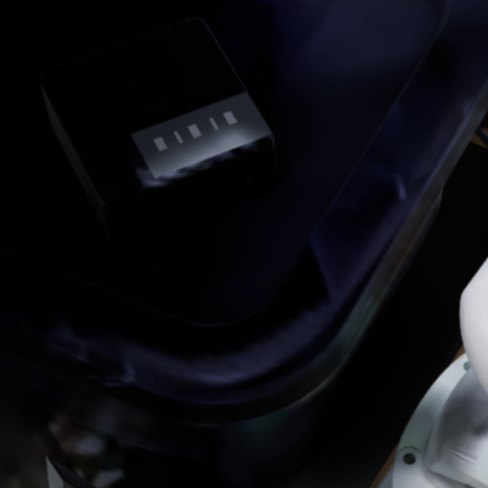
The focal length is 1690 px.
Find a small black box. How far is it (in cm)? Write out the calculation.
Pixel: (160, 105)
Endpoints: (127, 40), (197, 219)
Span in pixels = √((197 - 127)² + (219 - 40)²) = 192 px
Physical span ≈ 12.5 cm
Distance from the camera = focal length · physical span / span in pixels = 1690 · 12.5 / 192 = 110.0 cm
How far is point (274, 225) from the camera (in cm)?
103.3
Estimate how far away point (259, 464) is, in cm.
112.0
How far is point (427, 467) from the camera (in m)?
1.08
